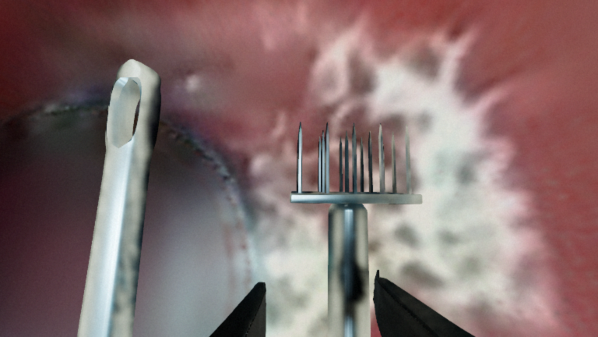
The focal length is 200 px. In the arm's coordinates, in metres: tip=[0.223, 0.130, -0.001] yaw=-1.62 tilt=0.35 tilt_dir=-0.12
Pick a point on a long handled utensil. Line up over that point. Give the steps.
Long handled utensil: at (126, 228)
Spot straight below the gripper: (314, 271)
Gap right in the image ≈ -0.083 m
Gap up in the image ≈ 0.025 m
Image right, in the arm's axes = (cos(yaw), sin(yaw)) = (cos(-1.62), sin(-1.62)) = (-0.049, -0.999)
Image up, in the arm's axes = (-sin(yaw), cos(yaw)) = (0.999, -0.049)
Move = gap right * image right + gap up * image up = -0.083 * (-0.049, -0.999) + 0.025 * (0.999, -0.049) = (0.029, 0.082) m
New position = tip + move = (0.223, 0.130) + (0.029, 0.082) = (0.252, 0.212) m
Distance to move = sqrt(0.029^2 + 0.082^2) = 0.087 m
Lined up before moving (within 0.02 m)? 0.087 >= 0.02, so no
